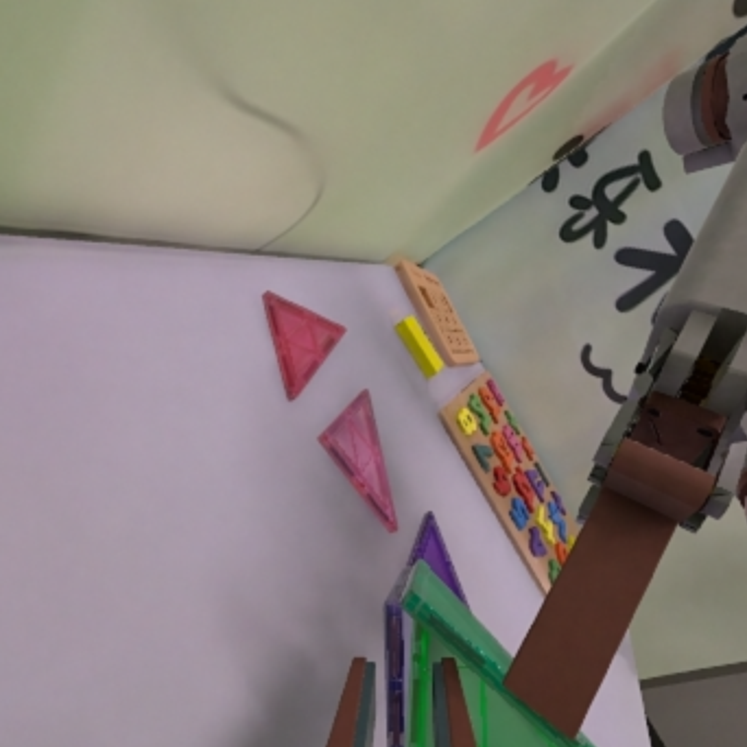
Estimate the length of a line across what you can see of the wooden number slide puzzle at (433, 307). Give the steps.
Real size ≈ 13.9 cm
Endpoints: (410, 262), (464, 366)
Size in the image = √((464 − 410)² + (366 − 262)²) = 117 px
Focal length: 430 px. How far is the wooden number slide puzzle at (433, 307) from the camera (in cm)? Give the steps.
Distance from the camera = focal length × real size / size in the image = 430 × 13.9 / 117 = 51.1 cm
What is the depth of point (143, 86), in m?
0.139
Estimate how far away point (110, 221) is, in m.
0.182
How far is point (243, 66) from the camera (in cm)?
15.3
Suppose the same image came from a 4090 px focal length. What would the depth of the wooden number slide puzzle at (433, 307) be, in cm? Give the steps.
Distance from the camera = focal length × real size / size in the image = 4090 × 13.9 / 117 = 485.9 cm
